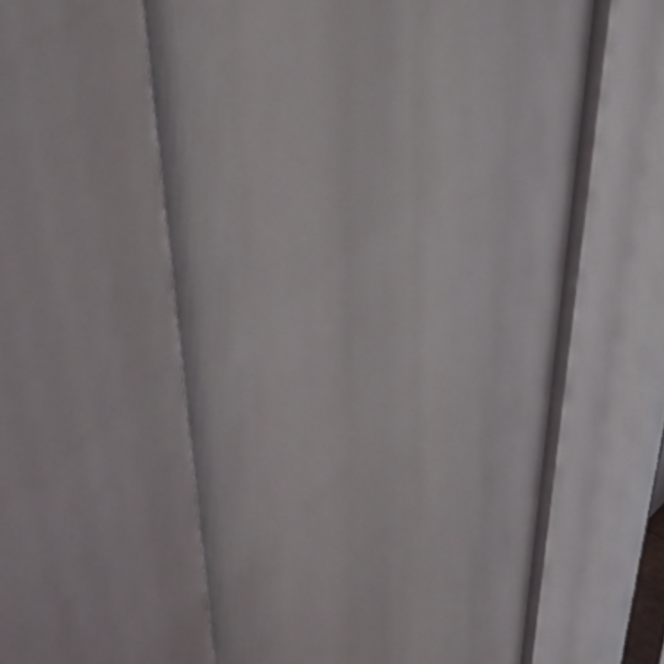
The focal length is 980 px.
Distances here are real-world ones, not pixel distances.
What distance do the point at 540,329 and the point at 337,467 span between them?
13.4cm

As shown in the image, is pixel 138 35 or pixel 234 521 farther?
pixel 234 521

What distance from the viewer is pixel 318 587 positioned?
44.0 cm

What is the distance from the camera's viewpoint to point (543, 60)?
1.303ft

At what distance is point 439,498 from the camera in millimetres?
481

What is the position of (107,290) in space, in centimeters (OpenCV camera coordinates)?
(-6.6, -1.2, 28.6)

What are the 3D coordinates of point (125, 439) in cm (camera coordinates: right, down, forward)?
(-6.6, 3.4, 31.5)

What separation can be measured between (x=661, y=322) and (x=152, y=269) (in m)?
0.352

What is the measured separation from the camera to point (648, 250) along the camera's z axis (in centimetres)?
50.9

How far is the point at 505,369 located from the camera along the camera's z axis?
18.68 inches

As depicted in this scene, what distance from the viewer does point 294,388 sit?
374 millimetres

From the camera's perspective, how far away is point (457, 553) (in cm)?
51.5

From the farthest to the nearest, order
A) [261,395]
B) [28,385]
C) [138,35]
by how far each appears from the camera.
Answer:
[261,395] → [28,385] → [138,35]

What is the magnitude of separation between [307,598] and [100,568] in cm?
13.1

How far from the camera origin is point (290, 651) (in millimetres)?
445

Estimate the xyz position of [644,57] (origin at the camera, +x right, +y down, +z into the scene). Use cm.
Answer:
(13.9, -12.2, 43.3)

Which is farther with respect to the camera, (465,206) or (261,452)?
(465,206)

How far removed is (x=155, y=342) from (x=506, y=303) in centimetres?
19.9

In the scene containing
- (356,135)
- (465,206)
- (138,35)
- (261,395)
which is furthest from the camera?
(465,206)

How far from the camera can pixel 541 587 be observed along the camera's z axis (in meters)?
0.584

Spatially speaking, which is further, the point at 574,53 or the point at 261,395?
the point at 574,53

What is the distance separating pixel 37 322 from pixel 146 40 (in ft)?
0.280

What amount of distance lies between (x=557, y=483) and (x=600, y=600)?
0.152 metres
